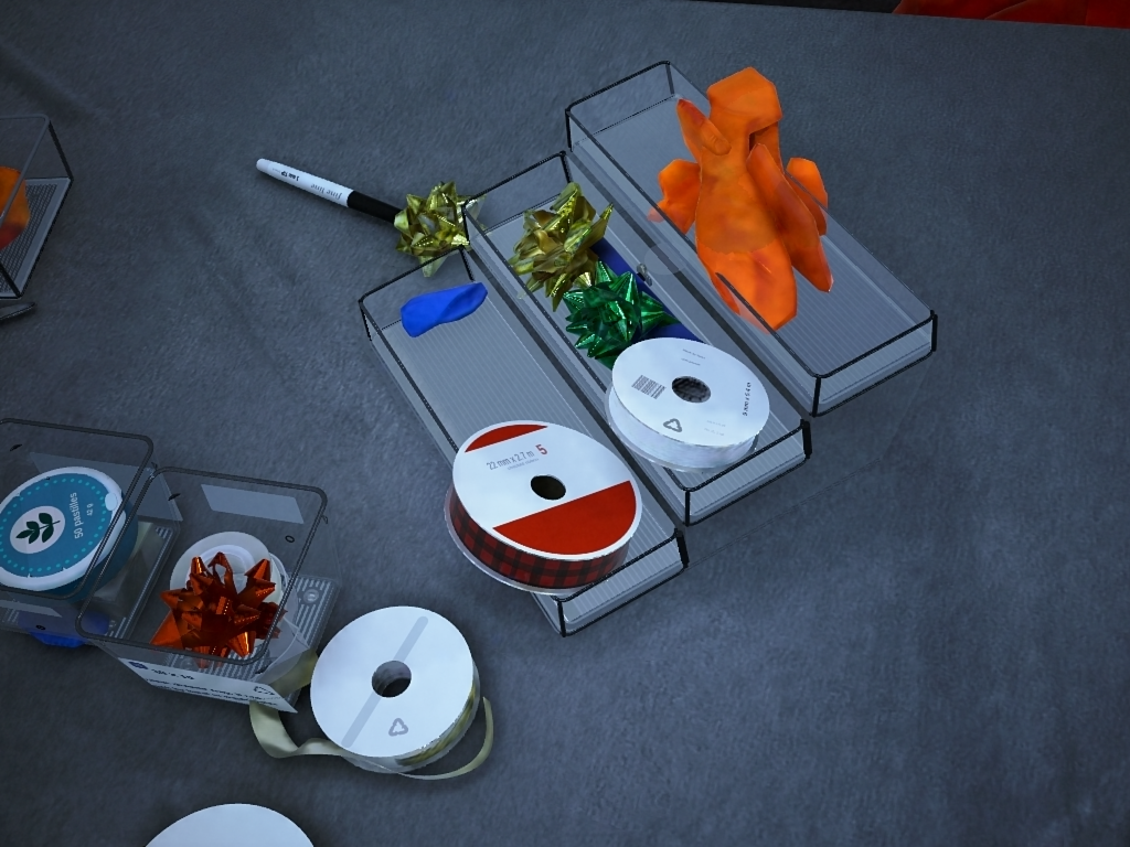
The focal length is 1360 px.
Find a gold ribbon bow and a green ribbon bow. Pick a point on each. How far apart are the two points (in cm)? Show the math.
Gold ribbon bow: pixel (566, 243), depth ≈ 75.8 cm
Green ribbon bow: pixel (595, 324), depth ≈ 75.5 cm
Gap in the image plane ≈ 4.8 cm
Depth gap = 75.8 − 75.5 = 0.3 cm
Straight-line distance = √(gap in the image plane² + depth gap²) = √(4.8² + 0.3²) = 4.8 cm
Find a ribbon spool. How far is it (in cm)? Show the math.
Location: (550, 526)
Edges: (452, 478), (631, 537)
Apparent size = √((631 − 452)² + (537 − 478)²) = 188 px
Actual size ≈ 9.4 cm
Depth = focal length × actual size ÷ apparent size = 1360 × 9.4 ÷ 188 = 68.0 cm
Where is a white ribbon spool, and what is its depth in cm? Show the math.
Location: (674, 405)
Edges: (612, 381), (760, 430)
Apparent size = √((760 − 612)² + (430 − 381)²) = 156 px
Actual size ≈ 7.7 cm
Depth = focal length × actual size ÷ apparent size = 1360 × 7.7 ÷ 156 = 67.1 cm
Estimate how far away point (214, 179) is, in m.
0.958
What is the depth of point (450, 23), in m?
1.031
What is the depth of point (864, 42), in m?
0.952
